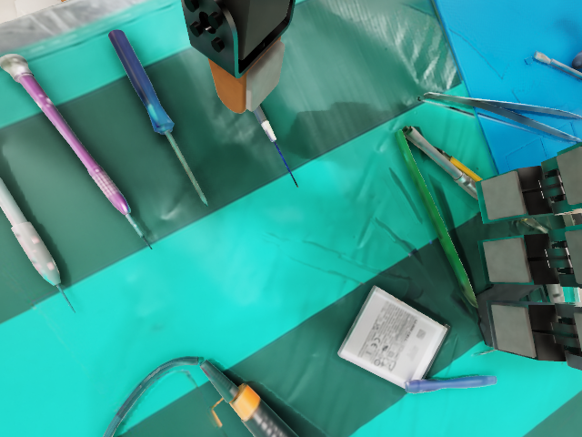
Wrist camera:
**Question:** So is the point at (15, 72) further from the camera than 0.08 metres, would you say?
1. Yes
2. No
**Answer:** 1. Yes

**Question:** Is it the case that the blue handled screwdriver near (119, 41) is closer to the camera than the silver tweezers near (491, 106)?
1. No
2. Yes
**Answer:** 2. Yes

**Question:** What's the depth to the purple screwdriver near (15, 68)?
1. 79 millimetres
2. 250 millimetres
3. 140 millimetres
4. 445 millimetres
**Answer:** 3. 140 millimetres

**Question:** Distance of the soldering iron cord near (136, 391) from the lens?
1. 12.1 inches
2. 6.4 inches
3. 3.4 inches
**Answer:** 2. 6.4 inches

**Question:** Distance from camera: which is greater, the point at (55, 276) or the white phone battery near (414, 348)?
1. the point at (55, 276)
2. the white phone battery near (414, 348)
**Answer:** 2. the white phone battery near (414, 348)

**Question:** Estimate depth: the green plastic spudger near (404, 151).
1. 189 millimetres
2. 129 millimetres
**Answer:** 1. 189 millimetres

